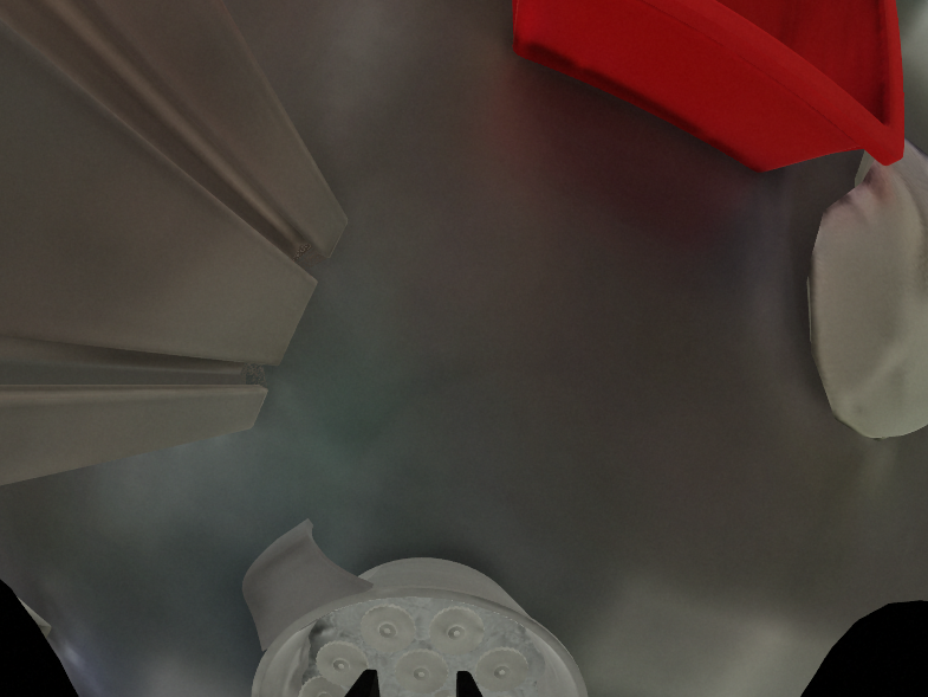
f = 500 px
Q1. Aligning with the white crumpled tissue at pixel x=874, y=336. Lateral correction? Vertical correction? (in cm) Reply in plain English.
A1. The alignment correction needed for the white crumpled tissue in the tool frame is 15.5 centimetres right and 8.9 centimetres up.

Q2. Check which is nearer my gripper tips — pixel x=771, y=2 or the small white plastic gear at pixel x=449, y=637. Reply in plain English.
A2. Measured against pixel x=771, y=2 and the small white plastic gear at pixel x=449, y=637, the gripper tips sit closer to the small white plastic gear at pixel x=449, y=637.

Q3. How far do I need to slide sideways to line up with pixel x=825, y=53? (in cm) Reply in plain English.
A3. I need to move sideways to line up with pixel x=825, y=53, and the move is 16.3 centimetres right.

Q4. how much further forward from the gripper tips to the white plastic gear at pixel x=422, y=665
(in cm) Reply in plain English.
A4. Along the tool axis, the white plastic gear at pixel x=422, y=665 sits beyond the tool tip by 1.3 centimetres.

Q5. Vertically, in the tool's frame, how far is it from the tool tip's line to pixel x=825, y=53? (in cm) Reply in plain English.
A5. In the gripper's own frame, pixel x=825, y=53's up/down displacement from the approach line is 20.2 centimetres up.

